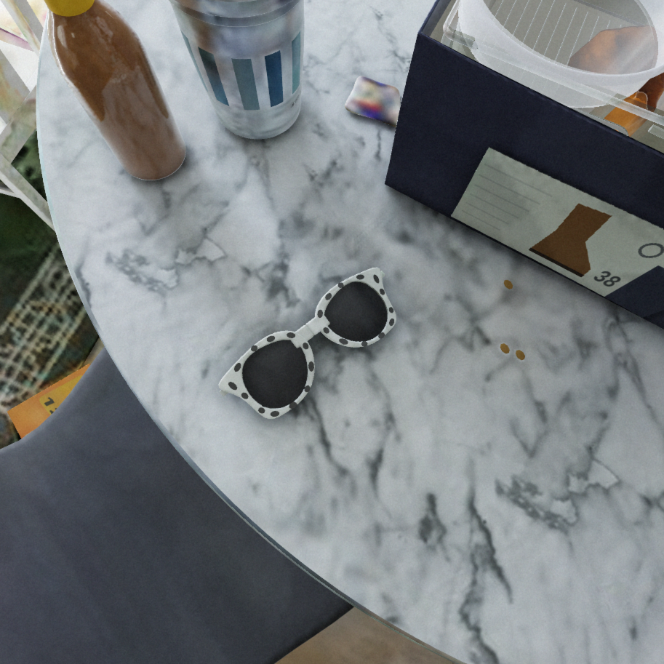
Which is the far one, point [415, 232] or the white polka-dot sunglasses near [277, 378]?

Point [415, 232].

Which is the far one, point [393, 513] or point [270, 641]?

Point [270, 641].

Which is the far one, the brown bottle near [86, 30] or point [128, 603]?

Point [128, 603].

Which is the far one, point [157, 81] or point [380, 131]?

Point [380, 131].

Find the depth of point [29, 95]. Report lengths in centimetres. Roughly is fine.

89 centimeters.

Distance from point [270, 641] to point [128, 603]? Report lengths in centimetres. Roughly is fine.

17 centimeters.

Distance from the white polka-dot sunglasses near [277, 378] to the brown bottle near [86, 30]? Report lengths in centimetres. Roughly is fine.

21 centimeters.

